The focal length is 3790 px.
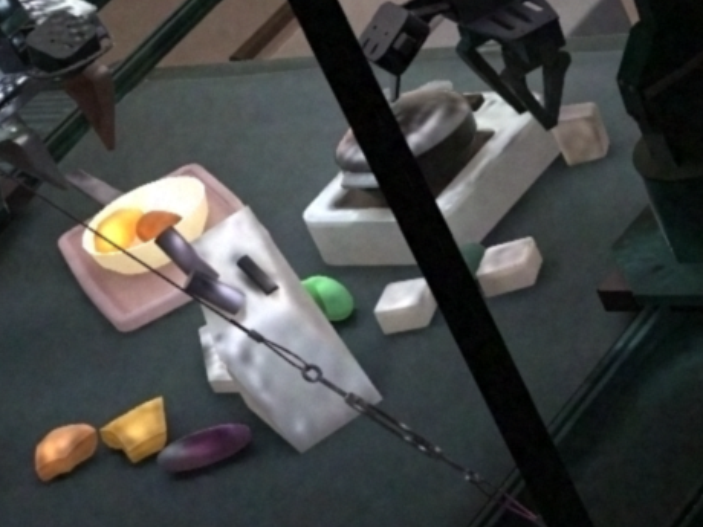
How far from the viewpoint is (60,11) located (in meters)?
3.090

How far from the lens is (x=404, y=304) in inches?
114.85

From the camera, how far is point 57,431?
296.5 centimetres

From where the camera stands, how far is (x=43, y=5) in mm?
3165

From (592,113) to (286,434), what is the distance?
1.291 feet

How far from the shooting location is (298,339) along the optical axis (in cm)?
286.3

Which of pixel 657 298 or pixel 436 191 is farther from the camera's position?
pixel 436 191

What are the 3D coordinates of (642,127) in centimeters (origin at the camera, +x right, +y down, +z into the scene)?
(21.1, -9.8, 273.6)

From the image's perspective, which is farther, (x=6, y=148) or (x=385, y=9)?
(x=6, y=148)

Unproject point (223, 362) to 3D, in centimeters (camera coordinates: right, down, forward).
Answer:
(-9.6, 7.5, 285.1)

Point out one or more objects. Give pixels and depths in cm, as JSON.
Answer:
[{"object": "toy knife", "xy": [202, 287], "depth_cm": 285.9}, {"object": "purple toy eggplant", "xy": [226, 437], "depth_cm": 285.9}, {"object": "dark grey pot", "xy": [443, 158], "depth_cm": 300.0}, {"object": "pale block", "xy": [514, 274], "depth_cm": 290.3}]

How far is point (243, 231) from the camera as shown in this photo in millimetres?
2909

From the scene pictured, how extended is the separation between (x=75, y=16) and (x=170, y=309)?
254 mm

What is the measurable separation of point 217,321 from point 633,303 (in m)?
0.322

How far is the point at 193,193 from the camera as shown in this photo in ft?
10.612

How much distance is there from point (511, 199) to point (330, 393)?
0.273 metres

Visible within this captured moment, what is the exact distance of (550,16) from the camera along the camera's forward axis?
2.873m

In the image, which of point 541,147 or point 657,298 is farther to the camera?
point 541,147
